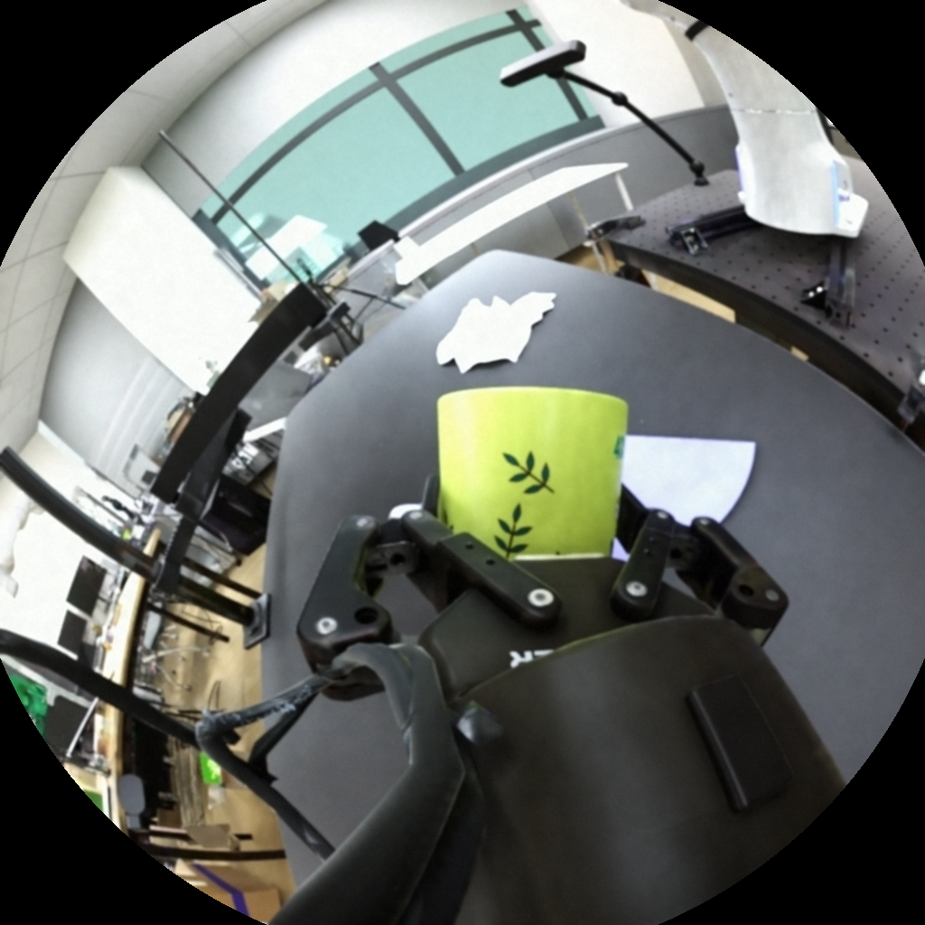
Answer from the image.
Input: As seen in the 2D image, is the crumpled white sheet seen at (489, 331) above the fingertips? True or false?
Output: True.
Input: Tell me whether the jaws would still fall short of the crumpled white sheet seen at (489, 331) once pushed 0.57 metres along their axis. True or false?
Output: false
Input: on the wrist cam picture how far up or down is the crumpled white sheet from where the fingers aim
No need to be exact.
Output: Approximately 0.08 metres up.
